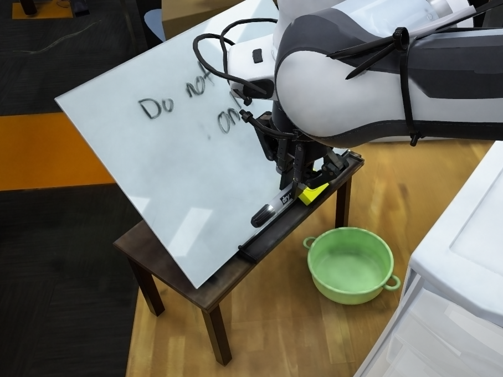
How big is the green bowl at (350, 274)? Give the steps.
Actual span ≈ 15.6 cm
Edges: (312, 277), (391, 251)
Span in the image = √((391 − 312)² + (277 − 251)²) = 83 px
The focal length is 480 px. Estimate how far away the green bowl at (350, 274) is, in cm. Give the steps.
Distance = focal length × actual span / span in the image = 480 × 15.6 / 83 = 90.2 cm
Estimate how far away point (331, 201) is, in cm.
106.1
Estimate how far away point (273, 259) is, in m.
0.954
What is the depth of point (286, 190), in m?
0.650
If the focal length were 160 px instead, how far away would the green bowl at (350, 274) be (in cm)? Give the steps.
Distance = focal length × actual span / span in the image = 160 × 15.6 / 83 = 30.1 cm
